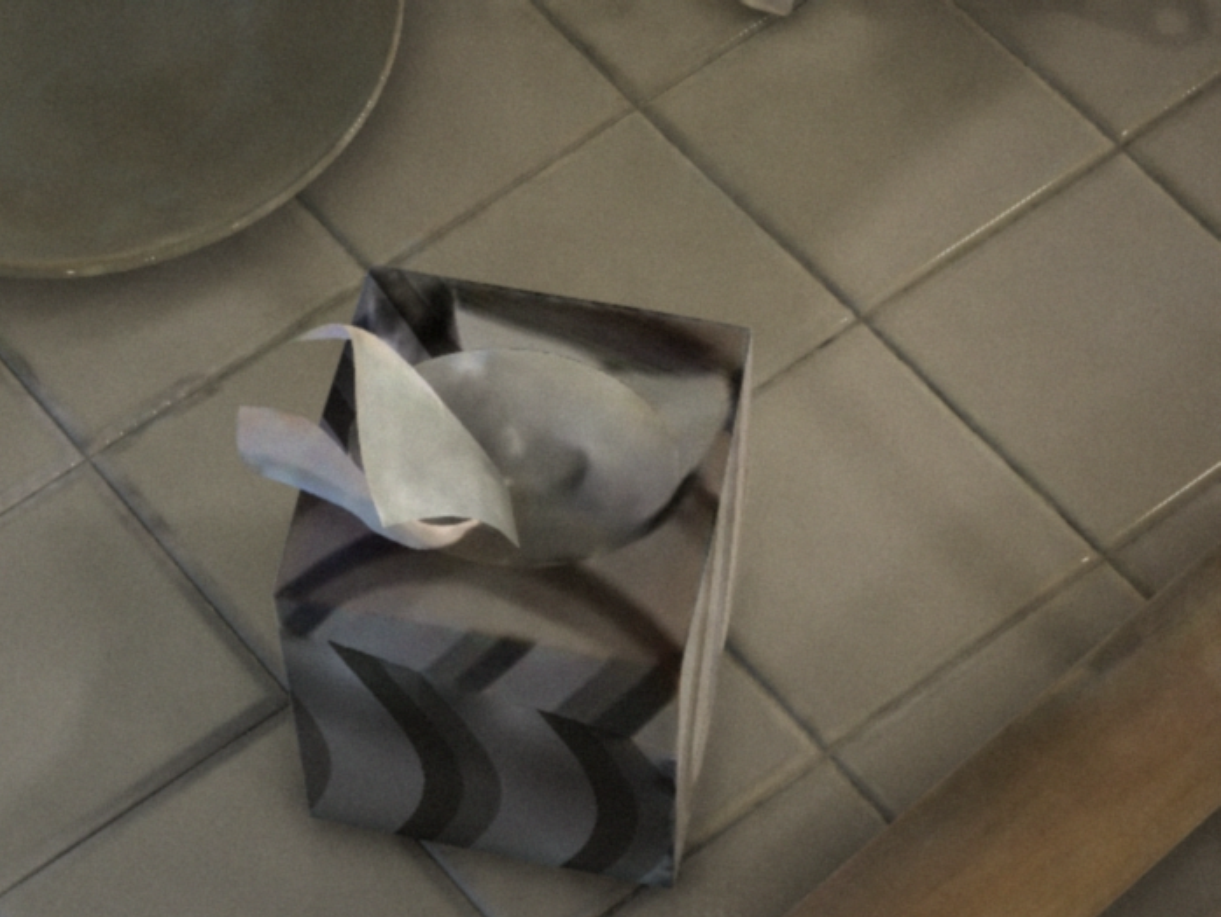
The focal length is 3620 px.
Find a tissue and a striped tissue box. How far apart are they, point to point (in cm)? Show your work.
Tissue: pixel (411, 438), depth ~ 94.1 cm
Striped tissue box: pixel (410, 676), depth ~ 97.5 cm
Difference in the image plane ~ 6.3 cm
Depth difference = 97.5 - 94.1 = 3.4 cm
Total distance = sqrt(difference in the image plane**2 + depth difference**2) = sqrt(6.3**2 + 3.4**2) = 7.2 cm
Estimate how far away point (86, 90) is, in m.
1.201
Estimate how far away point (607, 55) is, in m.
1.211
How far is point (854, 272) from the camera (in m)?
1.160
